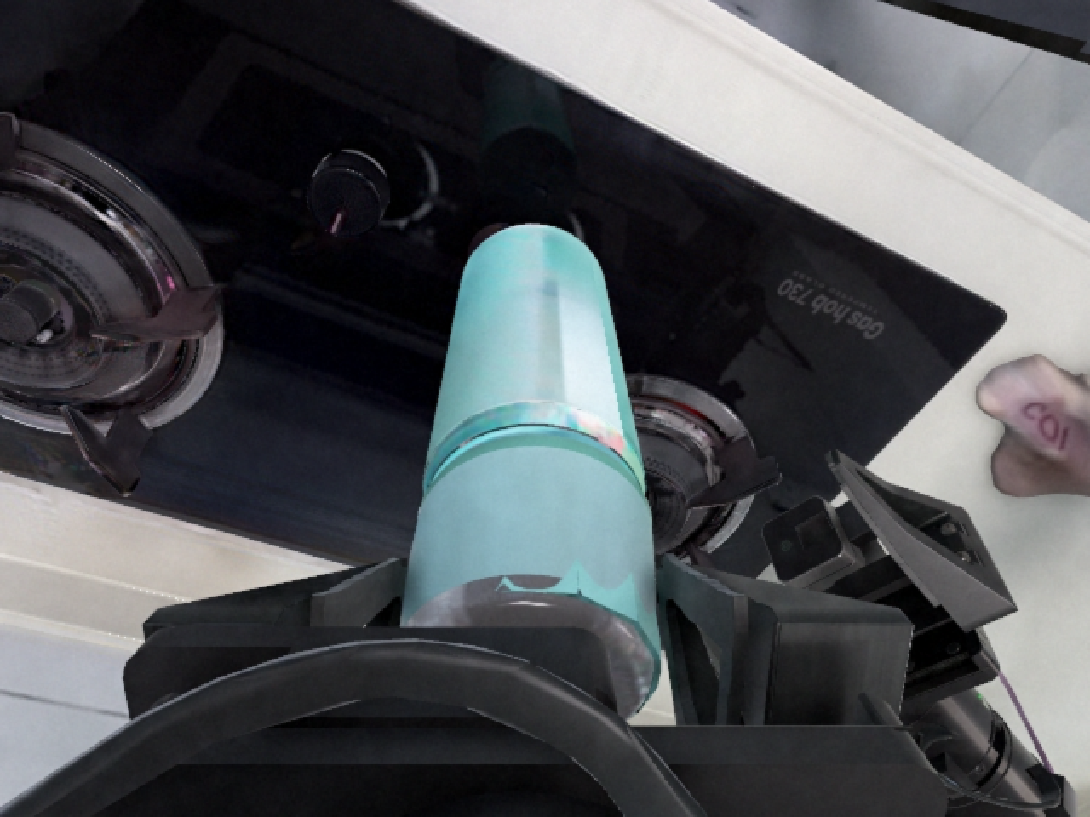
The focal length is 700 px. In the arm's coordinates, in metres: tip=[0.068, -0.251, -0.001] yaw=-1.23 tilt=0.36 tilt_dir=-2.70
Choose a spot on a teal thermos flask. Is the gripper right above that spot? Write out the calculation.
Teal thermos flask: at (528, 324)
Spot straight below the gripper: (531, 496)
Error right in the picture ≈ 0.000 m
Error up in the picture ≈ 0.031 m
Picture right, in the arm's axes = (cos(yaw), sin(yaw)) = (cos(-1.23), sin(-1.23)) = (0.334, -0.942)
Picture up, in the arm's axes = (-sin(yaw), cos(yaw)) = (0.942, 0.334)
Move = error right × picture right + error up × picture up = 0.000 × (0.334, -0.942) + 0.031 × (0.942, 0.334) = (0.029, 0.010) m
Goal = tip + move = (0.068, -0.251) + (0.029, 0.010) = (0.097, -0.241) m
Length of the move = √(0.029² + 0.010²) = 0.031 m
Lined up (within 0.02 m)? 0.031 ≥ 0.02, so no
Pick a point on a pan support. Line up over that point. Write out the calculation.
Pan support: at (113, 458)
Spot straight below the gripper: (531, 496)
Error right in the picture ≈ -0.262 m
Error up in the picture ≈ -0.144 m (measured parallel to the ground, though from here the point appears above the landing spot)
Picture right, in the arm's axes = (cos(yaw), sin(yaw)) = (cos(-1.23), sin(-1.23)) = (0.334, -0.942)
Picture up, in the arm's axes = (-sin(yaw), cos(yaw)) = (0.942, 0.334)
Move = error right × picture right + error up × picture up = -0.262 × (0.334, -0.942) + (-0.144) × (0.942, 0.334) = (-0.223, 0.199) m
Goal = tip + move = (0.068, -0.251) + (-0.223, 0.199) = (-0.155, -0.052) m
Length of the move = √((-0.223)² + 0.199²) = 0.299 m
Lined up already (within 0.02 m)? 0.299 ≥ 0.02, so no
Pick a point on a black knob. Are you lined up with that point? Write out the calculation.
Black knob: at (361, 194)
Spot straight below the gripper: (531, 496)
Error right in the picture ≈ -0.083 m
Error up in the picture ≈ 0.021 m
Picture right, in the arm's axes = (cos(yaw), sin(yaw)) = (cos(-1.23), sin(-1.23)) = (0.334, -0.942)
Picture up, in the arm's axes = (-sin(yaw), cos(yaw)) = (0.942, 0.334)
Move = error right × picture right + error up × picture up = -0.083 × (0.334, -0.942) + 0.021 × (0.942, 0.334) = (-0.008, 0.085) m
Goal = tip + move = (0.068, -0.251) + (-0.008, 0.085) = (0.060, -0.166) m
Length of the move = √((-0.008)² + 0.085²) = 0.085 m
Lined up (within 0.02 m)? 0.085 ≥ 0.02, so no
